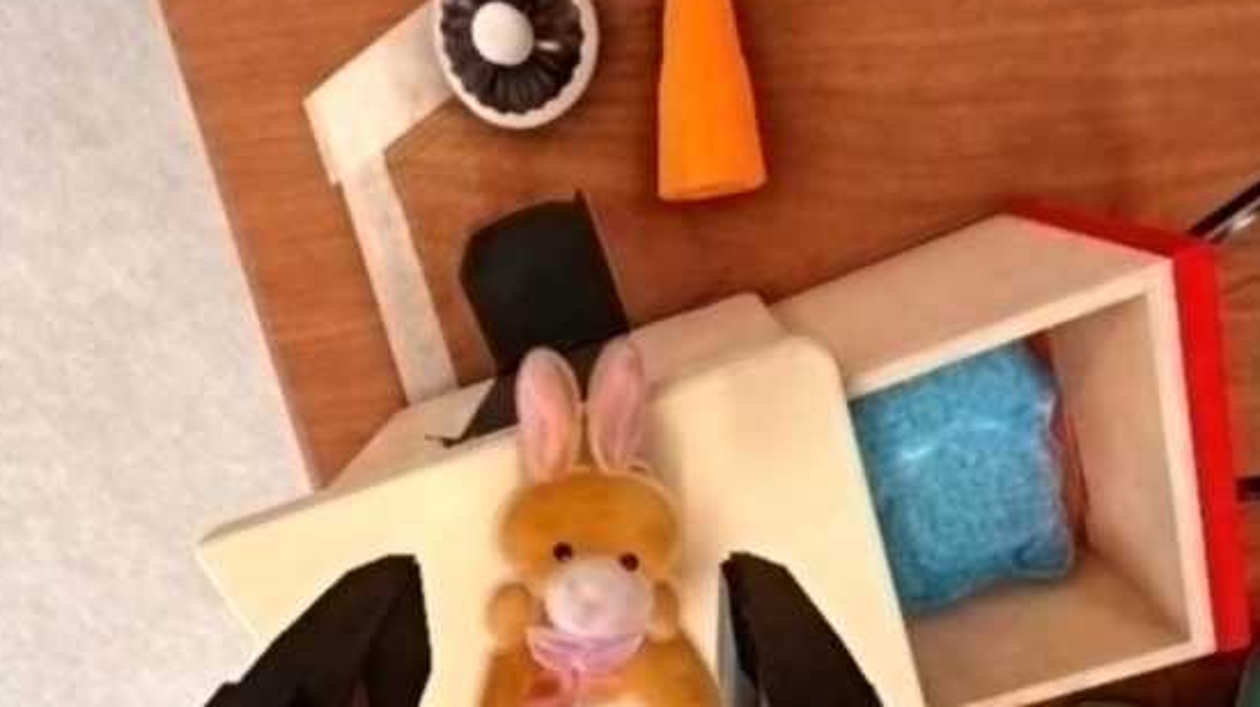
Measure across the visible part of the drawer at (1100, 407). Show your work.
True span ≈ 12.9 cm
Edges: (1047, 207), (1170, 663)
Span in pixels = sqrt((1170 - 1047)^2 + (663 - 207)^2) = 472 px
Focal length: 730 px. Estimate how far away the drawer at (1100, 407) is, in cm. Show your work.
Depth = focal length * true span / span in pixels = 730 * 12.9 / 472 = 20.0 cm
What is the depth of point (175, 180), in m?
0.862
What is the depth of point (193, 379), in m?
0.964
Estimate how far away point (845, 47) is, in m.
0.217
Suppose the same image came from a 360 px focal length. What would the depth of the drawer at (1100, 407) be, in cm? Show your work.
Depth = focal length * true span / span in pixels = 360 * 12.9 / 472 = 9.8 cm
